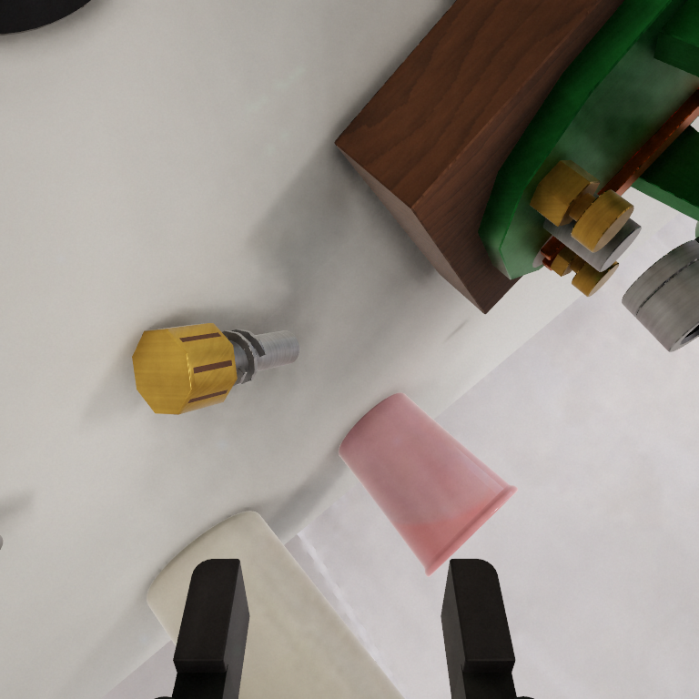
The camera is separated from the orange strip @ (623,179) by 19.1 centimeters.
Measured in 3D, the distance from the orange strip @ (623,179) to point (400,200) is 9.8 centimeters.
The actual distance between point (306,396) and the pink drinking cup @ (436,493) is close to 10.0 centimeters.
A straight line from point (524,24) to the pivot screw @ (185,362) would be 10.2 centimeters long.
The vector from point (450,394) to point (240,448) has a length of 25.0 centimeters.
In this photo, of the pink drinking cup @ (436,493) and the pivot screw @ (185,362), the one closer to the camera is the pivot screw.
Along the camera's viewing axis, point (400,200) is 13.1 centimeters out.
